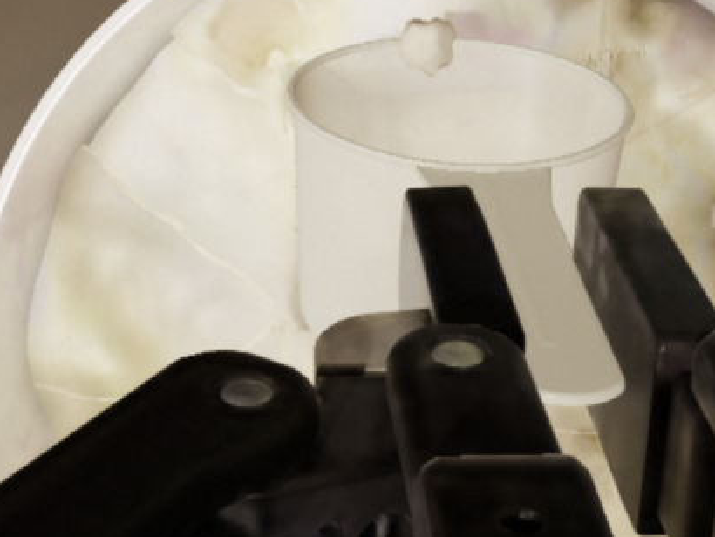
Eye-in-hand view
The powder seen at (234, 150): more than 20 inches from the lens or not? Nope
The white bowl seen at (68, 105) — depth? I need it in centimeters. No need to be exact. Roughly 26 centimeters.
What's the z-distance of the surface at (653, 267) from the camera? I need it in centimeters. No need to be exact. I'd say 15 centimeters.
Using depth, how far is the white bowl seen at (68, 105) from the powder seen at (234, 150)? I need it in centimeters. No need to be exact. Roughly 3 centimeters in a straight line.
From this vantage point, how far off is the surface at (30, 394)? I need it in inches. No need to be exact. Roughly 11 inches from the viewpoint.
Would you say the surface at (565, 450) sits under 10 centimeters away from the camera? Nope
